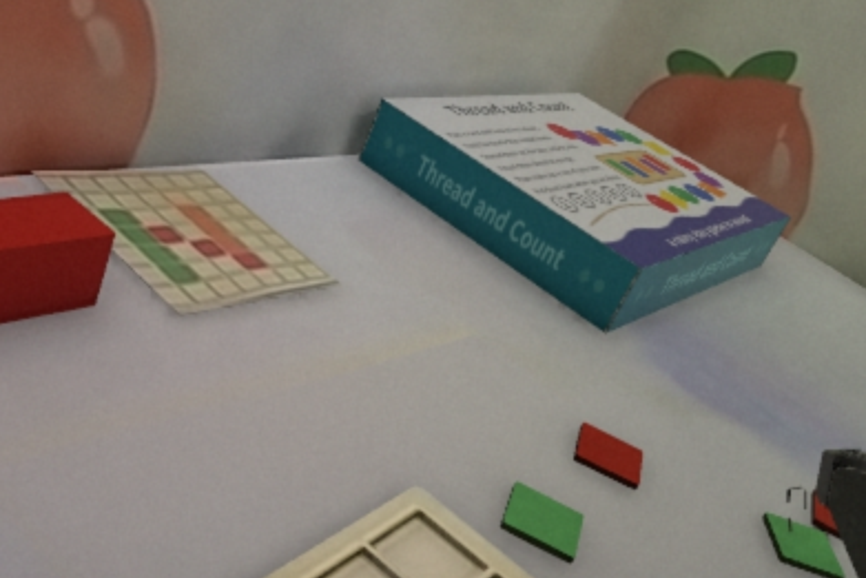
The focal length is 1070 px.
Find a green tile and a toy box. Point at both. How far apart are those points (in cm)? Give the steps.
Green tile: pixel (557, 532), depth ~ 33.8 cm
Toy box: pixel (534, 195), depth ~ 49.9 cm
Difference in the image plane ~ 12.7 cm
Depth difference = 49.9 - 33.8 = 16.1 cm
Straight-line distance = sqrt(difference in the image plane**2 + depth difference**2) = sqrt(12.7**2 + 16.1**2) = 20.5 cm
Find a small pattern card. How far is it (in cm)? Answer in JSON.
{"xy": [209, 242], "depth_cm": 42.0}
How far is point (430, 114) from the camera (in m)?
0.55
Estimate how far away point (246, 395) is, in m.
0.35
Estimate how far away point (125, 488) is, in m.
0.29
